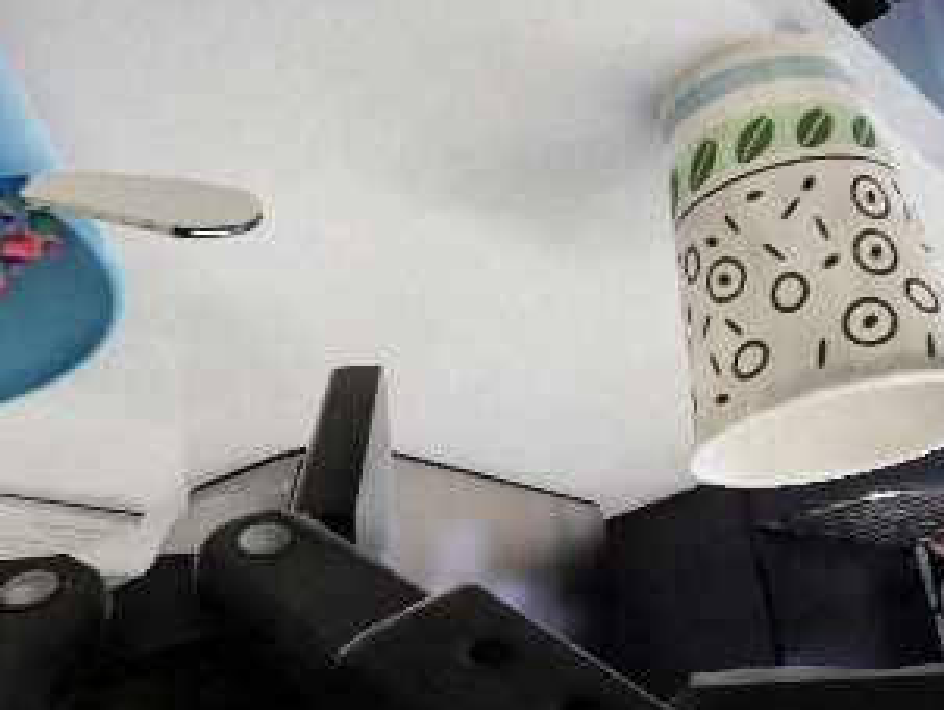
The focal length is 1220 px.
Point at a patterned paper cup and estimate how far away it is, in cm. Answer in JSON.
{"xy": [801, 308], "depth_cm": 31.0}
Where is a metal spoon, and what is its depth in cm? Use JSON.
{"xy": [223, 214], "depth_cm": 21.6}
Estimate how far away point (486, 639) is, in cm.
8.7
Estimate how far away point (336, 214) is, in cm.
41.1
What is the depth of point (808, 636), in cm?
76.8
